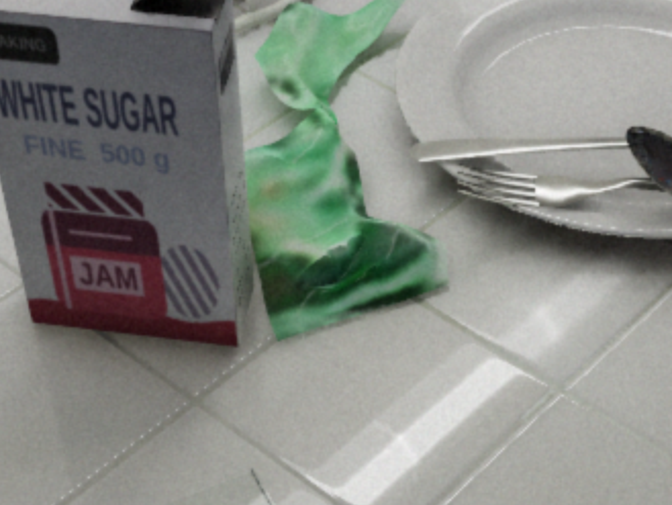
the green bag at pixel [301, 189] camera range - 27 inches
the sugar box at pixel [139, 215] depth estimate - 24 inches
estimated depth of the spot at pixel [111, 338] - 26 inches
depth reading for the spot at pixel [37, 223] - 25 inches
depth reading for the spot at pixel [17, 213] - 25 inches
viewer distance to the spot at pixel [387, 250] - 27 inches
